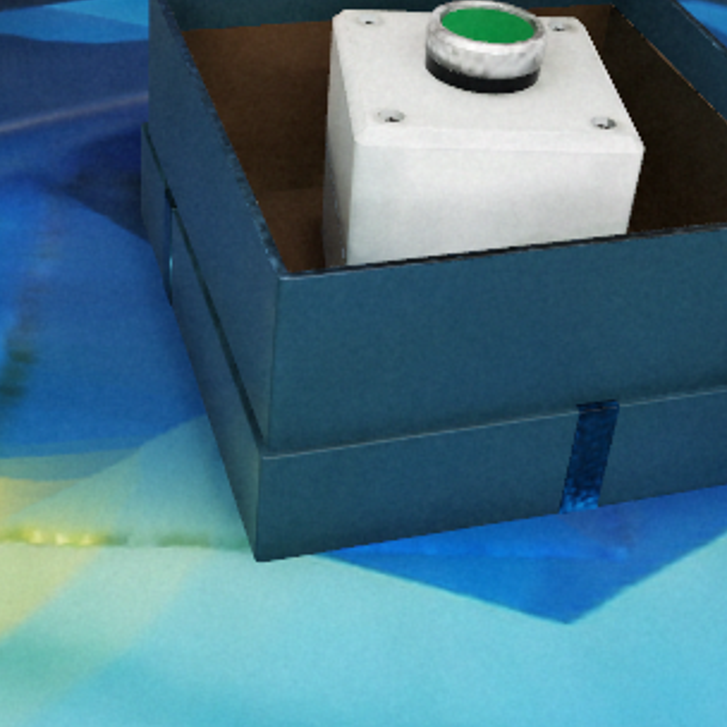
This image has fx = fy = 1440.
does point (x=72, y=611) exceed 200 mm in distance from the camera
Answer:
Yes.
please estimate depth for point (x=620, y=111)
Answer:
348 mm.
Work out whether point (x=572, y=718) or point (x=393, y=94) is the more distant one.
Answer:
Point (x=393, y=94).
